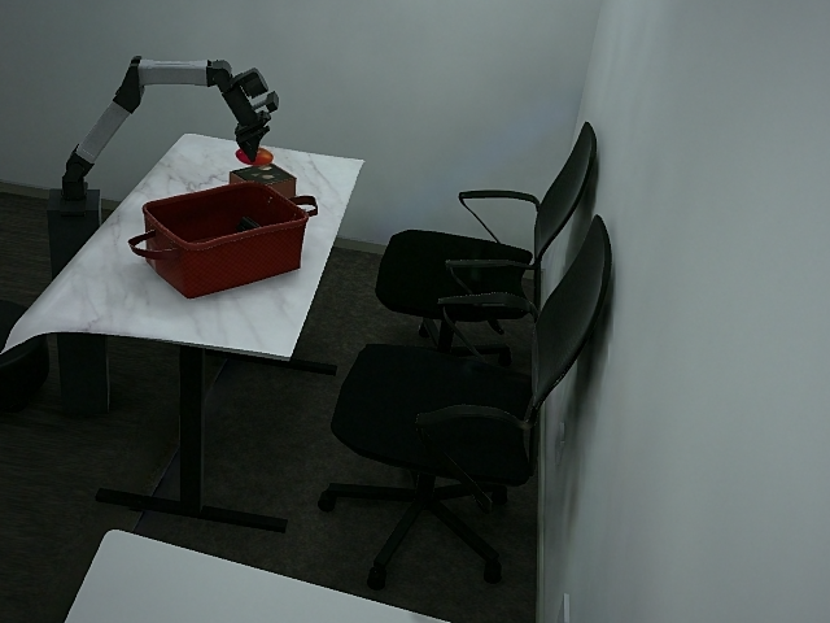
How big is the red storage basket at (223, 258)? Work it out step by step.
Real size ~ 43.4 cm
Edges: (141, 256), (308, 219)
Apparent size = sqrt((308 - 141)**2 + (256 - 219)**2) = 171 px
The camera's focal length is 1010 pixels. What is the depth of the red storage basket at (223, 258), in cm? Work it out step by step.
Distance from the camera = focal length * real size / apparent size = 1010 * 43.4 / 171 = 256.3 cm
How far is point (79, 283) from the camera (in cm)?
253.3
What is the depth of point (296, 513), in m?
2.972
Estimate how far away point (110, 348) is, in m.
3.568
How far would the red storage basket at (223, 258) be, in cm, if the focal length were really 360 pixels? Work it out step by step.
Distance from the camera = focal length * real size / apparent size = 360 * 43.4 / 171 = 91.4 cm
